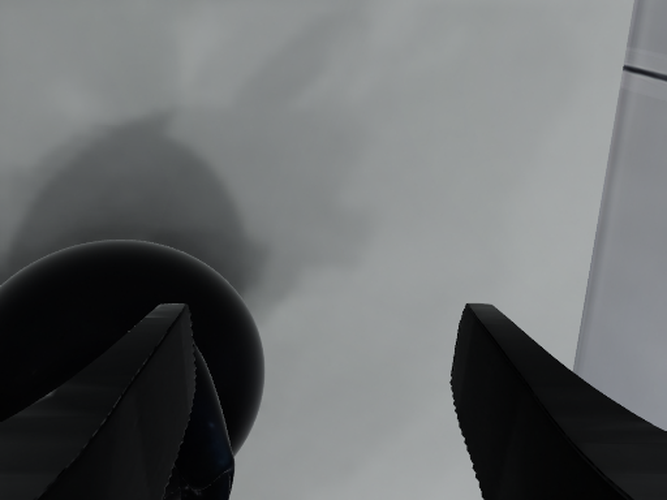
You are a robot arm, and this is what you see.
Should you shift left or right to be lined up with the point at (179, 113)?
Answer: left
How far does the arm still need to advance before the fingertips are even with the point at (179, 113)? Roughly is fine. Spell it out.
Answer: seventeen centimetres
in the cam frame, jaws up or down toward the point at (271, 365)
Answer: down
